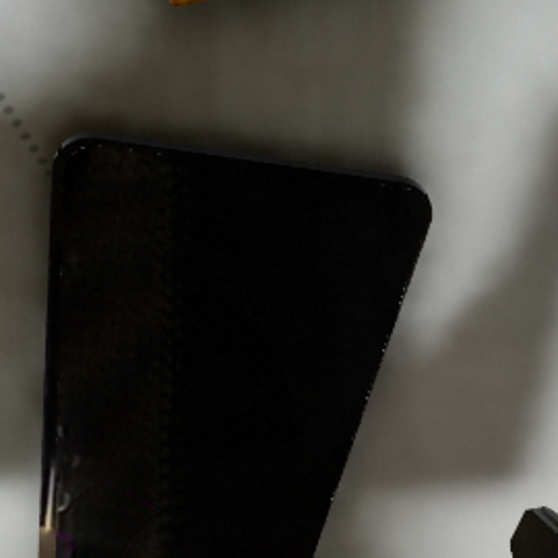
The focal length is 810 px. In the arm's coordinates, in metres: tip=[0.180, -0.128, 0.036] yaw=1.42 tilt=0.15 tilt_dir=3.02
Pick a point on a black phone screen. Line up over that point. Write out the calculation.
Black phone screen: at (191, 315)
Where the gripper would land: (233, 285)
Offset right in the image ≈ -0.009 m
Offset up in the image ≈ -0.007 m
Image right, in the arm's axes = (cos(yaw), sin(yaw)) = (cos(1.42), sin(1.42)) = (0.150, 0.989)
Image up, in the arm's axes = (-sin(yaw), cos(yaw)) = (-0.989, 0.150)
Move = offset right × image right + offset up × image up = -0.009 × (0.150, 0.989) + (-0.007) × (-0.989, 0.150) = (0.006, -0.010) m
New position = tip + move = (0.180, -0.128) + (0.006, -0.010) = (0.186, -0.138) m
Distance to move = √(0.006² + (-0.010)²) = 0.012 m
Lined up already (within 0.02 m)? 0.012 < 0.02, so yes
